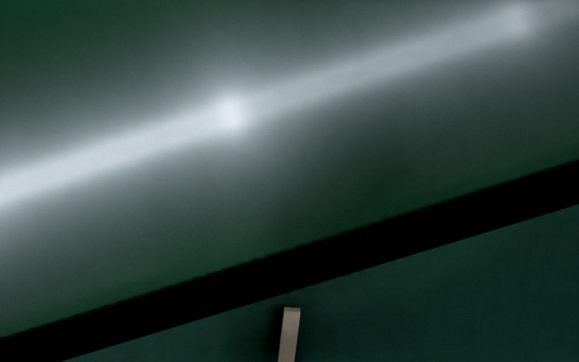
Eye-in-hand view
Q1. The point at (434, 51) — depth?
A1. about 0.113 m

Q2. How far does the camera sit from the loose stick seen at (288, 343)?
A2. about 0.116 m

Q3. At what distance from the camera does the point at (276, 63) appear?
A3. about 0.113 m

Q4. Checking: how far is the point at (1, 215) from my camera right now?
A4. about 0.121 m

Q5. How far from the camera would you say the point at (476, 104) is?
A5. about 0.116 m

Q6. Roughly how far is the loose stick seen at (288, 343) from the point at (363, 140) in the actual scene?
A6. about 0.039 m

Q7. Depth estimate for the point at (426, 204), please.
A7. about 0.123 m

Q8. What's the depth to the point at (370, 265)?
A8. about 0.114 m

